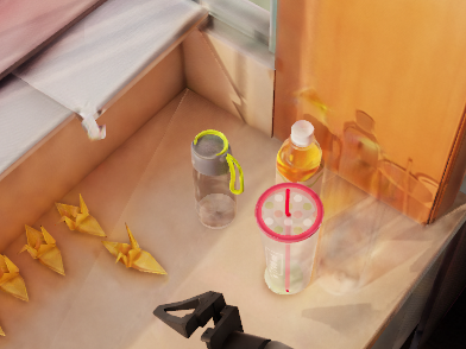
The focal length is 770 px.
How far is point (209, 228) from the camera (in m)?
1.224
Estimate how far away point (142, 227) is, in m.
1.226
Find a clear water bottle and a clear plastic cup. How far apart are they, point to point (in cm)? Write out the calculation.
Clear water bottle: at (206, 191), depth ≈ 113.4 cm
Clear plastic cup: at (294, 224), depth ≈ 101.2 cm
Gap across the image ≈ 12.9 cm
Depth gap = 113.4 − 101.2 = 12.2 cm
Straight-line distance = √(gap across the image² + depth gap²) = √(12.9² + 12.2²) = 17.8 cm
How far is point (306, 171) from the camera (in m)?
1.081
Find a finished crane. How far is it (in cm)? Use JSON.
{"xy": [126, 255], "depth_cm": 117.9}
